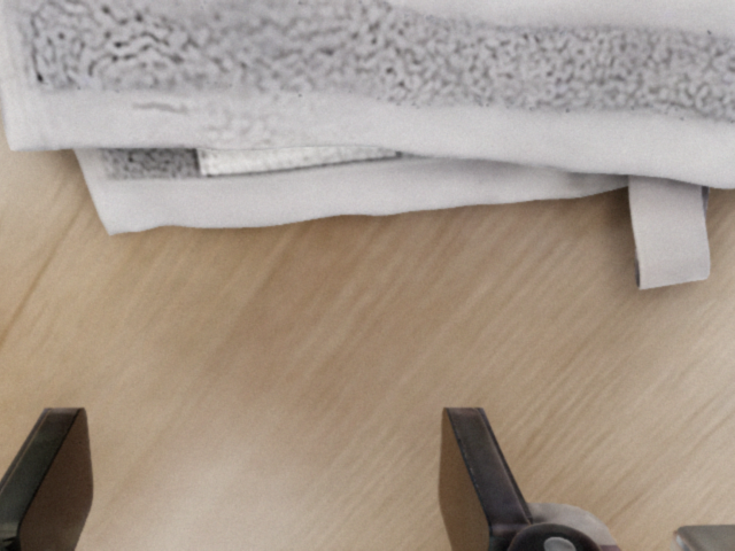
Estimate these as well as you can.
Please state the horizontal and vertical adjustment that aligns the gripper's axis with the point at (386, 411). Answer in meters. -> Move the gripper 0.029 meters right and 0.019 meters down.
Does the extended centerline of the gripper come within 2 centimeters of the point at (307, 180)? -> No
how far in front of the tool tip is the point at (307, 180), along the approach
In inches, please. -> I'd say 1.4 inches.
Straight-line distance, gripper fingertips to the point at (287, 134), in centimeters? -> The gap is 5.9 centimeters.
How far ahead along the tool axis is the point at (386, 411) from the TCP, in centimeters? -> 4.0 centimeters from the fingertips.
